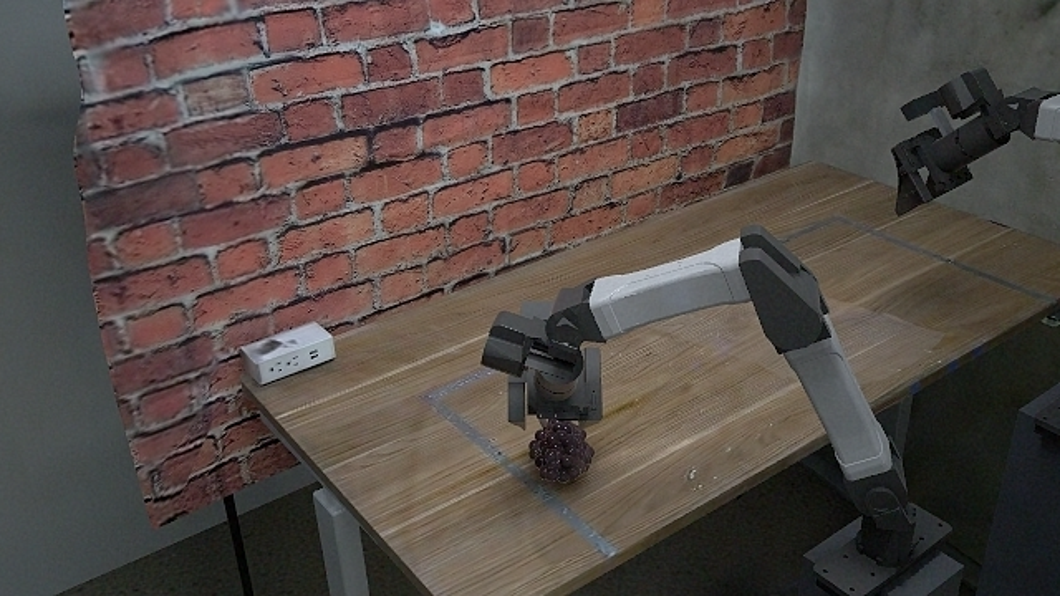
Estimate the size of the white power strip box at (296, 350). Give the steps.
Actual size ≈ 15.4 cm
Edge pixels: (245, 369), (332, 337)
Apparent size = √((332 − 245)² + (369 − 337)²) = 93 px
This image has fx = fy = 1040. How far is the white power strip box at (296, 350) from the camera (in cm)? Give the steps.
Distance = focal length × actual size / apparent size = 1040 × 15.4 / 93 = 172.2 cm
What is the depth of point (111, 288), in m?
1.599
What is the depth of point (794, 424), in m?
1.576
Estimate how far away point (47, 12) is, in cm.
203.3
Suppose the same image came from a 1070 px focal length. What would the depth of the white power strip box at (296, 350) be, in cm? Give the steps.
Distance = focal length × actual size / apparent size = 1070 × 15.4 / 93 = 177.2 cm
